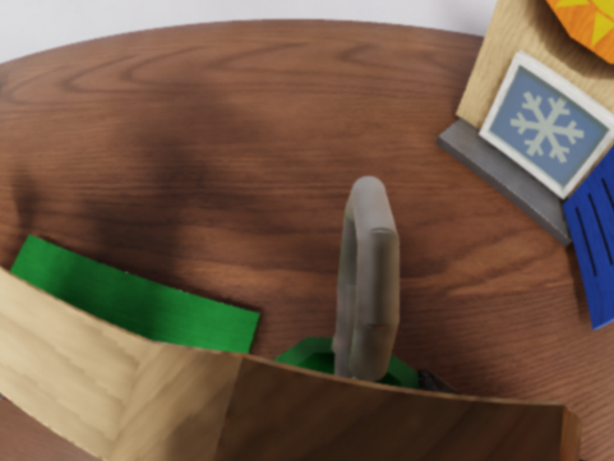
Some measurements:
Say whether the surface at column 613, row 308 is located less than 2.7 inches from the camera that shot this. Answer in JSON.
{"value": false}
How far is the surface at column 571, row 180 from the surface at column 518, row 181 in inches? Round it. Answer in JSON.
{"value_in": 2}
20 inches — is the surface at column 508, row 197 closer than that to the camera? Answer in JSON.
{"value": true}
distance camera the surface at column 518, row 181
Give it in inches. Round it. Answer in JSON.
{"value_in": 10}
